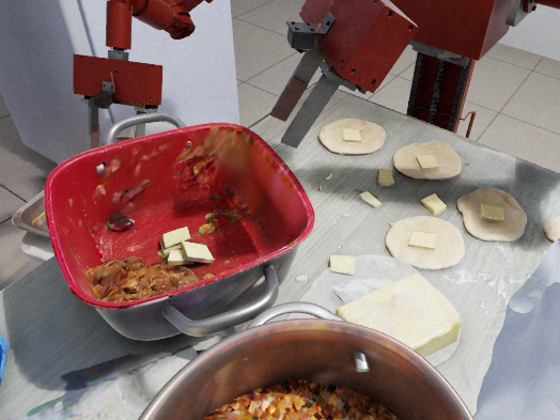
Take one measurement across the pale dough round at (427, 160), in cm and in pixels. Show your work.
Physical span ~ 11.1 cm
Opposite edges: (391, 160), (461, 160)
Apparent span = 461 - 391 = 70 px
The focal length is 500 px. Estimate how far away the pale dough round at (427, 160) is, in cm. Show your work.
Depth = focal length * physical span / apparent span = 500 * 11.1 / 70 = 79.3 cm
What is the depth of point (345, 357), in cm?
40.4
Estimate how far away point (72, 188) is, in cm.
56.1
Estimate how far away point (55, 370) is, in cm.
48.1
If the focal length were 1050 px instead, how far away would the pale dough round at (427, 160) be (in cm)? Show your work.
Depth = focal length * physical span / apparent span = 1050 * 11.1 / 70 = 166.5 cm
